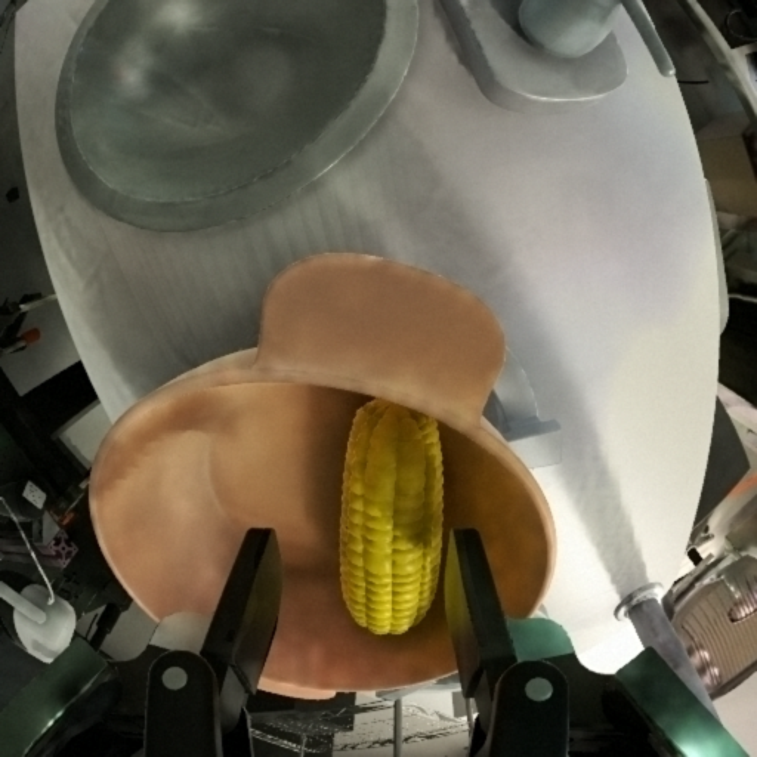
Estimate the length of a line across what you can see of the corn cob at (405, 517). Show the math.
Real size ≈ 2.8 cm
Edges: (341, 514), (443, 519)
Size in the image = √((443 − 341)² + (519 − 514)²) = 102 px
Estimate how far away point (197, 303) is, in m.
0.14
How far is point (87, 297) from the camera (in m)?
0.13
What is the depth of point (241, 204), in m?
0.12
